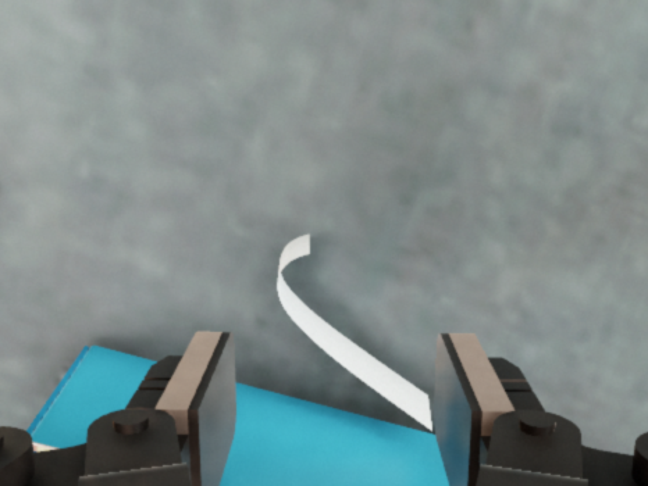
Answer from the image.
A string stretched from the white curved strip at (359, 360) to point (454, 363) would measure 3.5 inches.
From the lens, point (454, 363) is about 5.4 inches away.
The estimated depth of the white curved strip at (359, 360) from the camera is 8.8 inches.
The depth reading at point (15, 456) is 4.1 inches.
